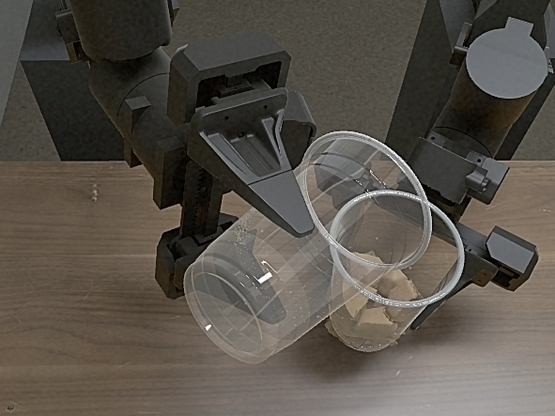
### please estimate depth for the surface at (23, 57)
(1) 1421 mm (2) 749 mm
(2) 749 mm

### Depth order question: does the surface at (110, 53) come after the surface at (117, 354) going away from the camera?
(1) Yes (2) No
(2) No

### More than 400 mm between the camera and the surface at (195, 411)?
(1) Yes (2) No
(1) Yes

